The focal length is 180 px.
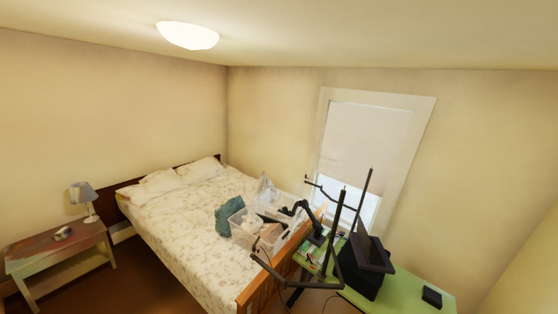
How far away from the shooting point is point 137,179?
250.9 centimetres

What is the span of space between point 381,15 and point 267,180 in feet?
6.886

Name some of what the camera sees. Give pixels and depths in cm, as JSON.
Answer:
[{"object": "pillow", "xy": [195, 172], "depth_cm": 268.0}, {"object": "teal bag", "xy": [239, 204], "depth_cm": 190.9}, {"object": "white plastic bag", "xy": [248, 223], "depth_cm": 175.1}, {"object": "bedside lamp", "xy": [94, 197], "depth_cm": 202.4}]

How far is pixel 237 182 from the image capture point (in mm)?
2838

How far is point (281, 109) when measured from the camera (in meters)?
2.626

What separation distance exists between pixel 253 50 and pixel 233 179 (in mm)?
1972

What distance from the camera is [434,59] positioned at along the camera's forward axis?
45.04 inches

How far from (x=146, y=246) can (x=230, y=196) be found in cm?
137.1

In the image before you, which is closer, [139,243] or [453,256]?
[453,256]

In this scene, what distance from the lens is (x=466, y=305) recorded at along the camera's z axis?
5.686 feet

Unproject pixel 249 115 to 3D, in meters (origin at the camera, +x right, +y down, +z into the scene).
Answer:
(-0.492, -0.686, 3.084)

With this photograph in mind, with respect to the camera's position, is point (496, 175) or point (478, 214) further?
point (478, 214)

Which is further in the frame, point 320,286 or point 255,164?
point 255,164

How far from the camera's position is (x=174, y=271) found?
5.562ft

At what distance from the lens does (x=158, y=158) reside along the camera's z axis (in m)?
2.703

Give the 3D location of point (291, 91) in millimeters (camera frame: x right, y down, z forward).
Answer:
(169, -866, 2455)

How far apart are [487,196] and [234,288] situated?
212.9cm

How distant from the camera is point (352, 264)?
1.480m
